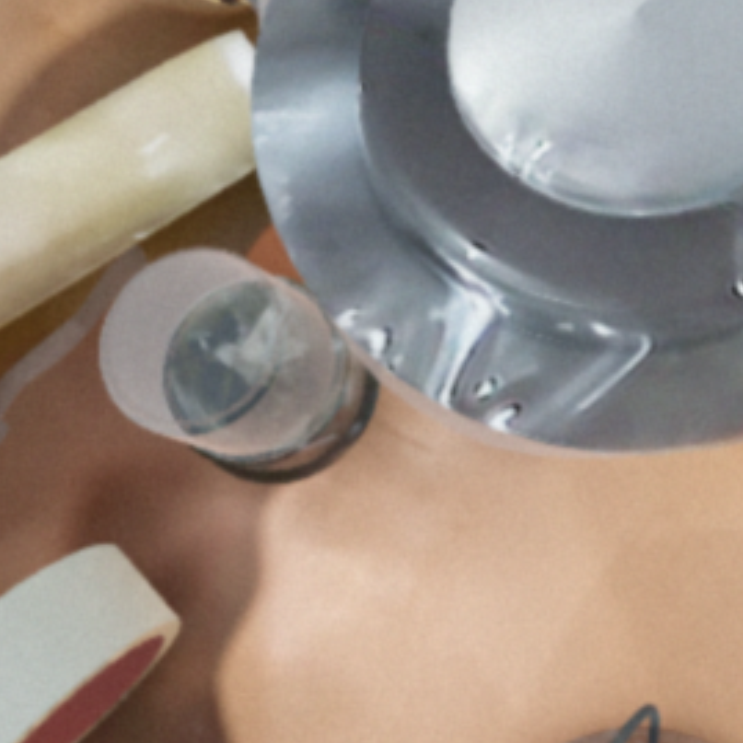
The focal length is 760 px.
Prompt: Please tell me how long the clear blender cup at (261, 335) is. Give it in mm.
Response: approximately 100 mm

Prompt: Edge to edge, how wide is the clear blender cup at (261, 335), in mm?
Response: approximately 66 mm

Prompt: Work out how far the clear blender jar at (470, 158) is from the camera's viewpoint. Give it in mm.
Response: approximately 134 mm

